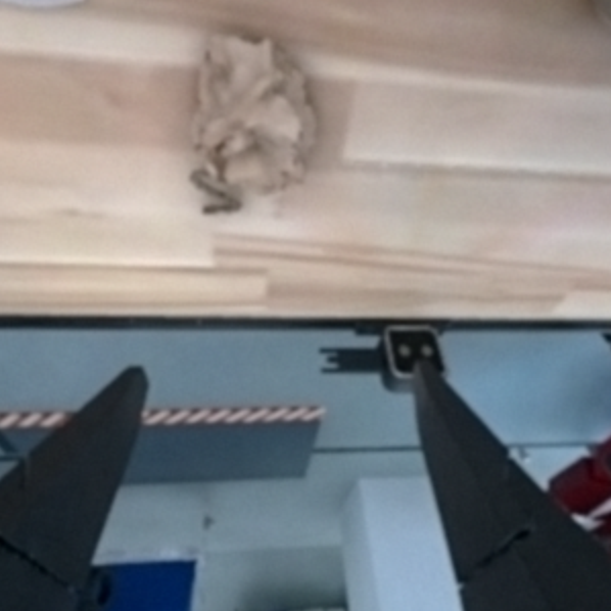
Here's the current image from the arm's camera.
Does the camera see the point at x=135, y=419 at a greater distance than the brown crumpled paper seen at x=262, y=109? Return a boolean.
False
Quick one: depth of the point at x=366, y=240?
274 mm.
How far away does the point at x=199, y=76 sit from the point where this was shot?
185 mm.
How far is the point at x=454, y=454 from where the picture was taken?
98 mm.
camera to the point at x=399, y=332 distance pls
332 mm.
